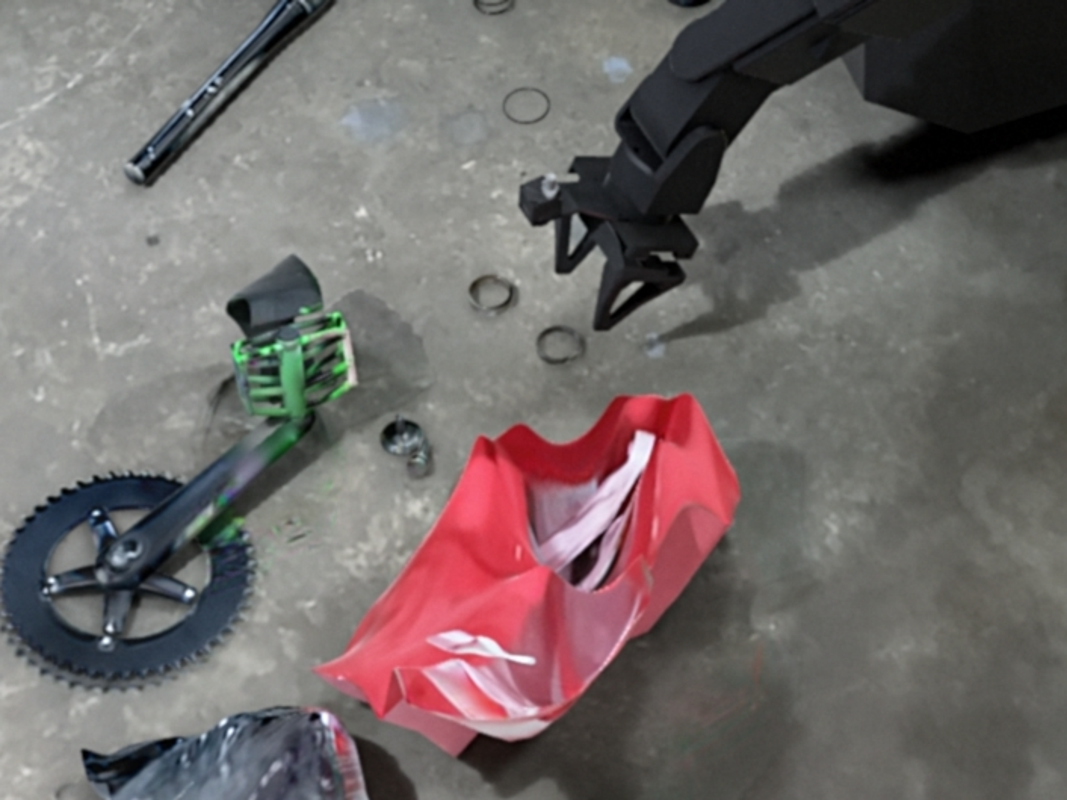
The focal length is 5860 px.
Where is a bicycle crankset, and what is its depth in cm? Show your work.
Position in the image: (224, 586)
Edge pixels: (43, 660), (349, 342)
Span in pixels = √((349 − 43)² + (660 − 342)²) = 441 px
Real span ≈ 33.1 cm
Depth = focal length × real span ÷ span in pixels = 5860 × 33.1 ÷ 441 = 439.8 cm
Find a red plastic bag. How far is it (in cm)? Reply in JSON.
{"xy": [501, 641], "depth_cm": 413.1}
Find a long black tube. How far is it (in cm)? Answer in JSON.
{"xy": [250, 49], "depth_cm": 464.2}
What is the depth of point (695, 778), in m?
4.235
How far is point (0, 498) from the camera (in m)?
4.419
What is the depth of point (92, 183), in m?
4.599
